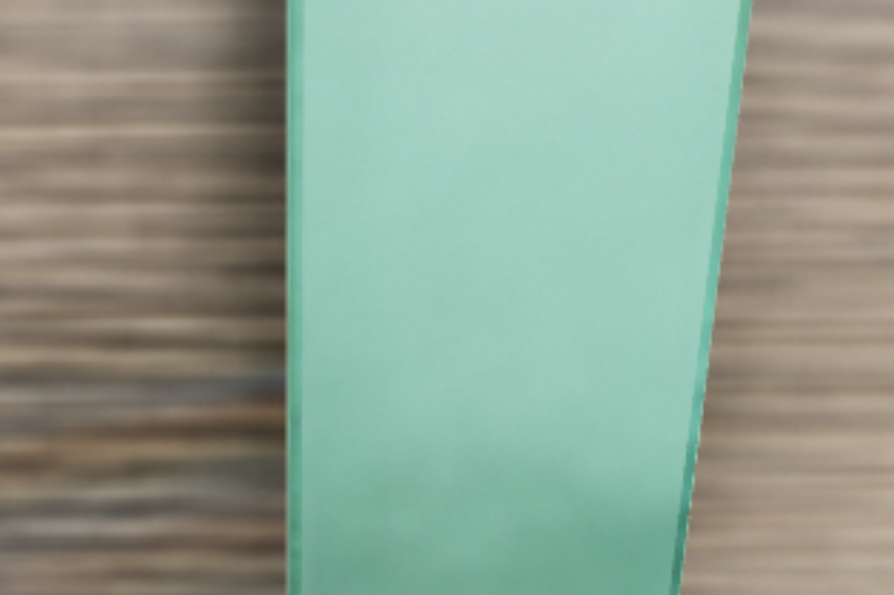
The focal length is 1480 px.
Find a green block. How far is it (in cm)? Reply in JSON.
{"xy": [562, 83], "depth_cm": 9.3}
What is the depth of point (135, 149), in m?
0.126
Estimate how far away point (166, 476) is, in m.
0.137
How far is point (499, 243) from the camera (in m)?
0.097
